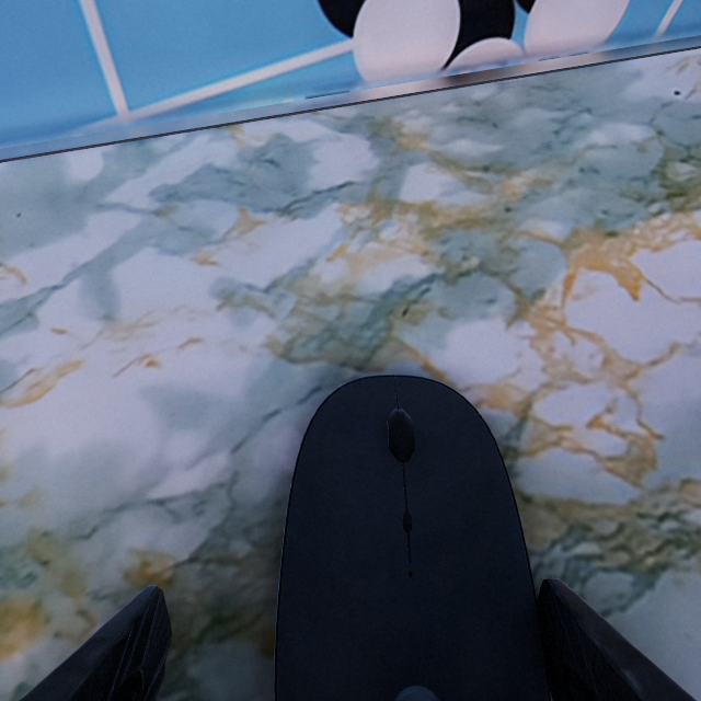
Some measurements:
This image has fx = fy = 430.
true distance the spot at <515, 125> to the spot at <467, 233> = 0.065 m.
which nearer the spot at <560, 375> vs the spot at <42, 167> = The spot at <560, 375>.
line length the spot at <2, 538> to the spot at <501, 94> = 0.244 m.
the spot at <467, 233> vs the spot at <501, 94> nearer camera = The spot at <467, 233>.
the spot at <651, 289> behind the spot at <2, 538> (depth) = 0.031 m.
the spot at <515, 125> depth value = 0.184 m.
